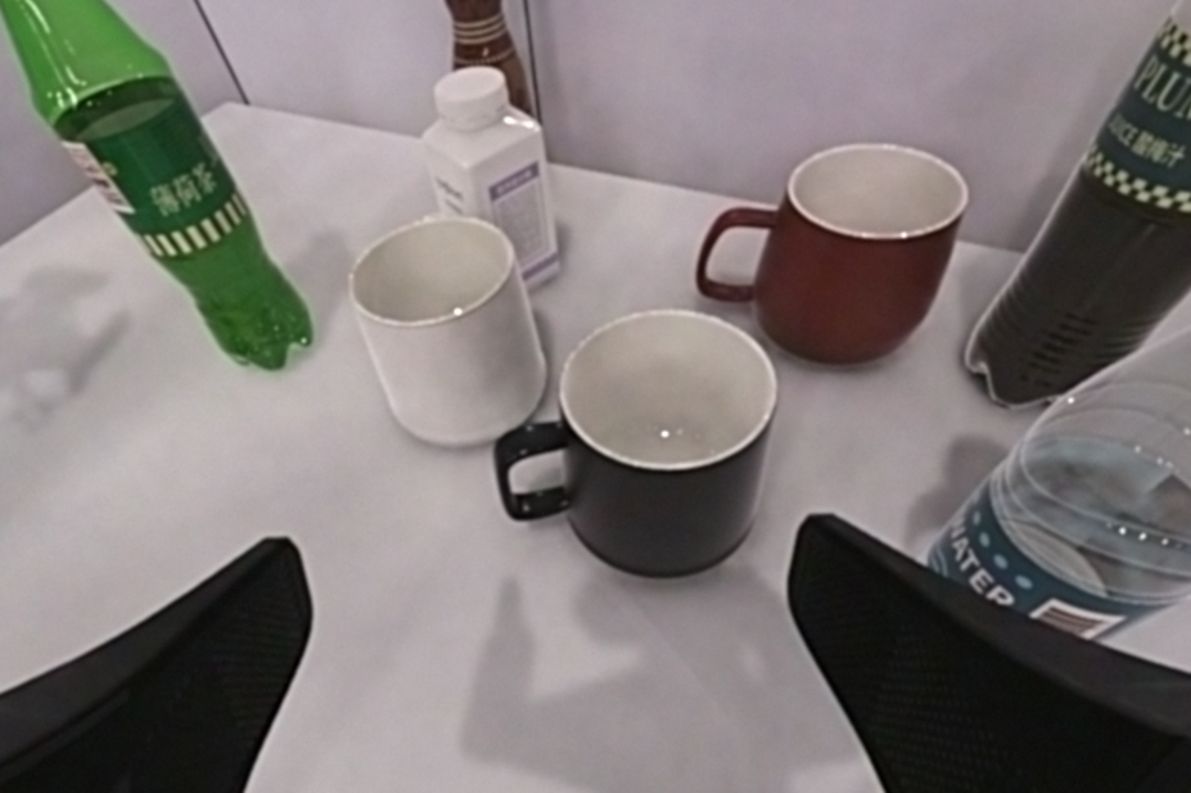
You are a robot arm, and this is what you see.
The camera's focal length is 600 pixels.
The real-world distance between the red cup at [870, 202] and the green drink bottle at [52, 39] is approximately 39 cm.
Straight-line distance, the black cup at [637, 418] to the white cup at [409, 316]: 15 cm.
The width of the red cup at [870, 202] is 11 cm.
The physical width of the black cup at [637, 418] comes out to 9 cm.
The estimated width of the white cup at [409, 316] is 8 cm.
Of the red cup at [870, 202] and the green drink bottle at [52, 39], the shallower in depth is the green drink bottle.
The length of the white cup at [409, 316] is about 12 cm.
